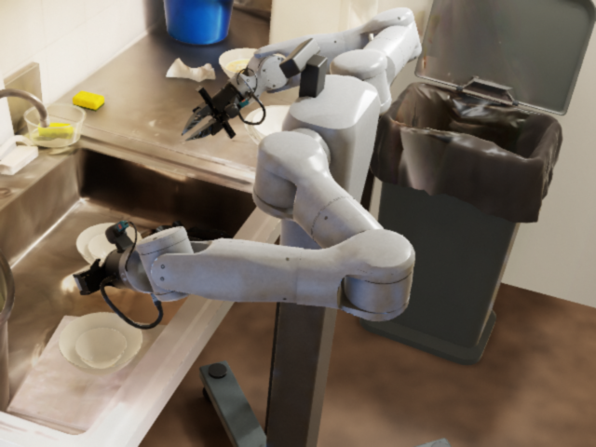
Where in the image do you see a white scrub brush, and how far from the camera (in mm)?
(6, 164), 2055 mm

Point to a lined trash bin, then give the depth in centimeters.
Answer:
(511, 141), 278.8 centimeters

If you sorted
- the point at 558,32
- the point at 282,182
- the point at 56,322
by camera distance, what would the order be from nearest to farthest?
1. the point at 282,182
2. the point at 56,322
3. the point at 558,32

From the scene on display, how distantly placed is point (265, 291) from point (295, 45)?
0.923 m

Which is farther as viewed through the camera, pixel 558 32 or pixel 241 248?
pixel 558 32

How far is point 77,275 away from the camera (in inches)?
56.60

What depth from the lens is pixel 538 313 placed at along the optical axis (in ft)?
10.544

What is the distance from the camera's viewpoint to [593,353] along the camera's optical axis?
10.054 ft

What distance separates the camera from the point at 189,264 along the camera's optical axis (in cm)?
128.2

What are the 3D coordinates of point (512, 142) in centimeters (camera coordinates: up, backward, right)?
(25.1, -278.6, 66.9)

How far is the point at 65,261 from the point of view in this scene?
207.8 centimetres

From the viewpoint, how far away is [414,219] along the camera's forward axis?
2.750 metres

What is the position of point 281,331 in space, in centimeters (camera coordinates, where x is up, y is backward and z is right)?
(-23.0, -191.6, -3.5)

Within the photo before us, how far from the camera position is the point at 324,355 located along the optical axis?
198.4cm

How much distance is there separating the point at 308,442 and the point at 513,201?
3.033 ft

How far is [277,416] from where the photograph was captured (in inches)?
81.21

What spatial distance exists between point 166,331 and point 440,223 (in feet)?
4.183

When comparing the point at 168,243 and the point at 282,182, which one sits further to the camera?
the point at 282,182

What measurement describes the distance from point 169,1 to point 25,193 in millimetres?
911

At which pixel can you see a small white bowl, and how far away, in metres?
(90,344), 1.807 metres

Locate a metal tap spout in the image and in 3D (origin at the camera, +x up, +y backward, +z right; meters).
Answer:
(37, 101), at (0.253, -1.860, -0.541)
